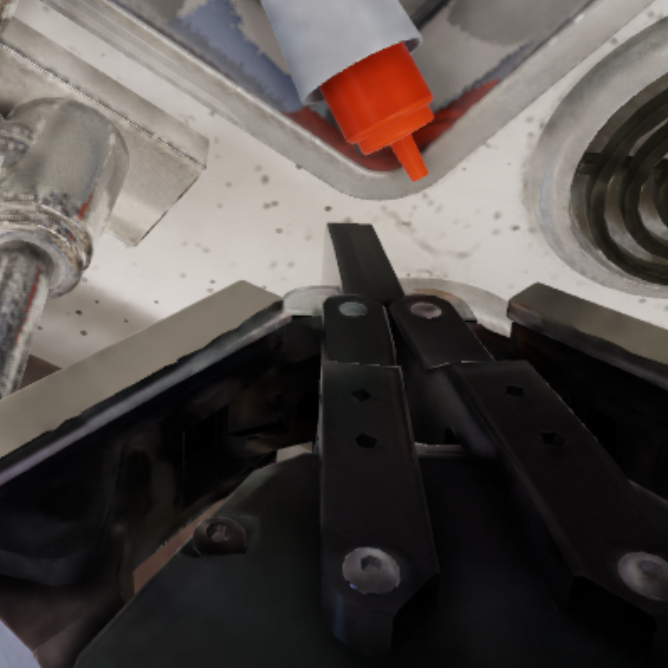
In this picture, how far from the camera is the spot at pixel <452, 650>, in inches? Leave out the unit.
3.0
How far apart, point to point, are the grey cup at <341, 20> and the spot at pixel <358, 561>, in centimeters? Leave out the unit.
21.4
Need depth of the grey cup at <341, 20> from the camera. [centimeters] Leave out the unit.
24.8
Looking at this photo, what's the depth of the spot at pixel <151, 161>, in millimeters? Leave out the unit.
261
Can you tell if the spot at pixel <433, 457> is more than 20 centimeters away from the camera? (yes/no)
No
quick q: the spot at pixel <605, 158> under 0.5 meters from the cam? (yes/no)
Yes
